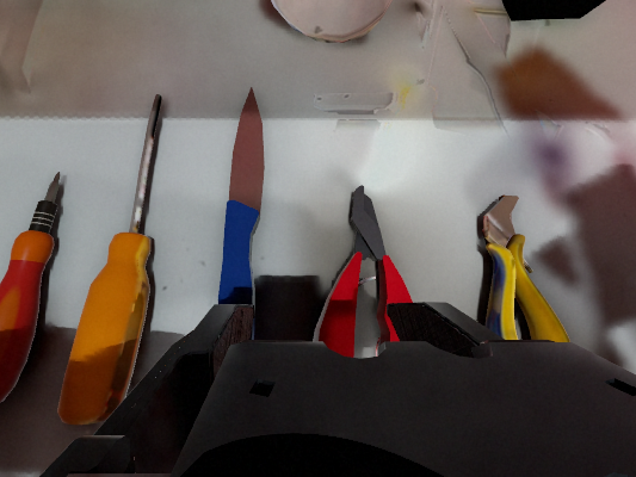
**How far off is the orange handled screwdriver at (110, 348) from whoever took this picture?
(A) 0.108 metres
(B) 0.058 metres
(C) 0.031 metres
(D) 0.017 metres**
(A)

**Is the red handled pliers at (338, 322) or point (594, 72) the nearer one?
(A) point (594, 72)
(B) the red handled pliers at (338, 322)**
(B)

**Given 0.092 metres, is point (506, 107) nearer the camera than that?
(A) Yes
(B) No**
(B)

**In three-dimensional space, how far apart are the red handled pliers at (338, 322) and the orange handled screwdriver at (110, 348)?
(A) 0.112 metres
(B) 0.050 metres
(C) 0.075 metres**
(A)

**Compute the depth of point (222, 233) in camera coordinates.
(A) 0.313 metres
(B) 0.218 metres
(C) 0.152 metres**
(C)

